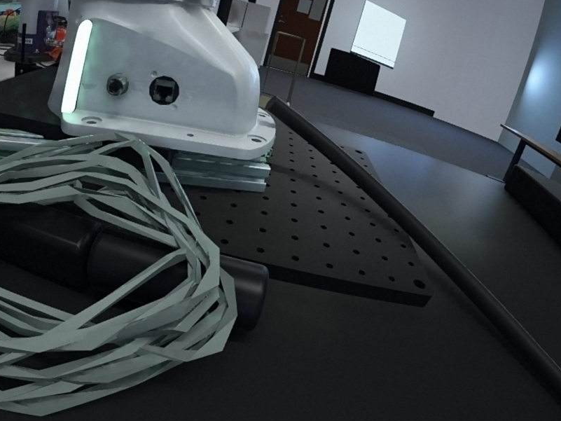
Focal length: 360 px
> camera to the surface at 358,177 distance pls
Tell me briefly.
The camera depth at the surface at 358,177 is 33.6 cm.
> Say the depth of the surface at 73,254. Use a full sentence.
The camera is separated from the surface at 73,254 by 16.8 cm.
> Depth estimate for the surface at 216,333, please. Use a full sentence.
The surface at 216,333 lies at roughly 15.0 cm from the camera.
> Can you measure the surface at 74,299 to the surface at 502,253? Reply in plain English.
Straight-line distance, the surface at 74,299 to the surface at 502,253: 43.7 cm.
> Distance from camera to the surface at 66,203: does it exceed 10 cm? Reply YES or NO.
YES
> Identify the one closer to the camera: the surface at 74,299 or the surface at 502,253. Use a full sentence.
Of the surface at 74,299 and the surface at 502,253, nearest the camera position is the surface at 74,299.
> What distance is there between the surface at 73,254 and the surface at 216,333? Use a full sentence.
Measured point to point, the surface at 73,254 and the surface at 216,333 are 8.7 cm apart.
